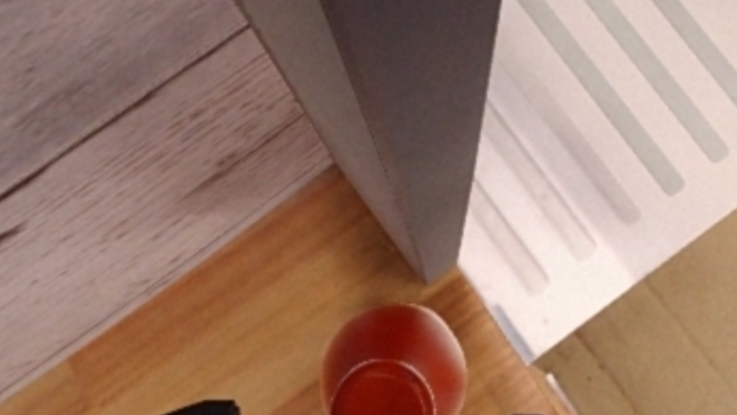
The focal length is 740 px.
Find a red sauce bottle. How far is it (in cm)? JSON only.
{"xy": [377, 403], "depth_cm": 11.2}
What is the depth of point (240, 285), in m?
0.224
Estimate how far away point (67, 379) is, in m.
0.219
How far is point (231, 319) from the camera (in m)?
0.223
